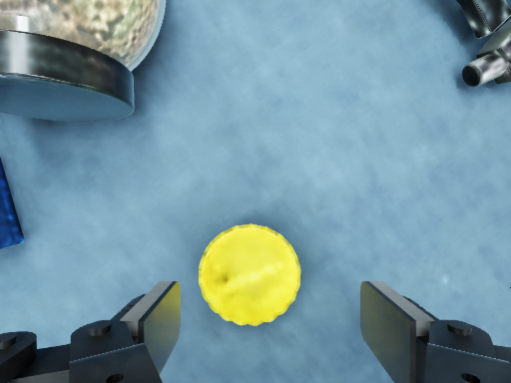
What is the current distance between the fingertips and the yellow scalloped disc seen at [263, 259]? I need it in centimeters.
4.6 cm

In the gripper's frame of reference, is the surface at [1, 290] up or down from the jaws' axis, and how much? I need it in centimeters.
down: 1.0 cm

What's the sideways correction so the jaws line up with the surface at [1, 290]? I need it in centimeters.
left: 14.2 cm

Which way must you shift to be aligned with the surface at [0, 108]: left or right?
left

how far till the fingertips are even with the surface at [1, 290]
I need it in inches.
1.9 in

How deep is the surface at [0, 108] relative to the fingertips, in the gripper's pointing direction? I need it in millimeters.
17 mm

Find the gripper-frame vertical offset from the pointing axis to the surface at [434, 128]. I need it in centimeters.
up: 7.7 cm

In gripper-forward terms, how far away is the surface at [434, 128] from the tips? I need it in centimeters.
4.8 cm

